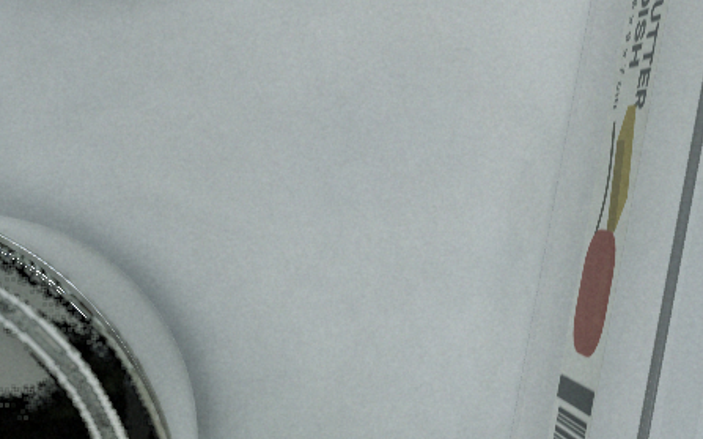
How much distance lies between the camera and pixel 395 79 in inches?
9.14

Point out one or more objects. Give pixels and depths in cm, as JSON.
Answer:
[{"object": "silver pot", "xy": [140, 328], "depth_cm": 20.2}]

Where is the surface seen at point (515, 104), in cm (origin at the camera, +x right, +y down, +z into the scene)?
(3.3, -2.3, 23.3)

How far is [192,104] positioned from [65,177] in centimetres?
3.0

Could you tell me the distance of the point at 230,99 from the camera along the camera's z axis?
9.09 inches

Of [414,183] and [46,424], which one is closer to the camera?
[46,424]

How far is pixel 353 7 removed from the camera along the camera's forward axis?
0.760ft

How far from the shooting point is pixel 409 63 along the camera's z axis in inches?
9.15

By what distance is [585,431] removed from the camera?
0.194 metres

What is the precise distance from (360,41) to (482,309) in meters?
0.059

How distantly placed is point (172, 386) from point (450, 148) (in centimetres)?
7.4

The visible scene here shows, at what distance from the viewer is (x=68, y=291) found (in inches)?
6.44

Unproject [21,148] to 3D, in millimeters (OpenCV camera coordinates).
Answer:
(-67, -14, 229)

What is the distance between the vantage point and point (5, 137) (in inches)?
9.02

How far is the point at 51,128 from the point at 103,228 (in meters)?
0.023

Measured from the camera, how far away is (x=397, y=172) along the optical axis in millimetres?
233

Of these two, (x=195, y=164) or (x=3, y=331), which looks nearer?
(x=3, y=331)

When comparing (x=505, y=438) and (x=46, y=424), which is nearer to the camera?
(x=46, y=424)
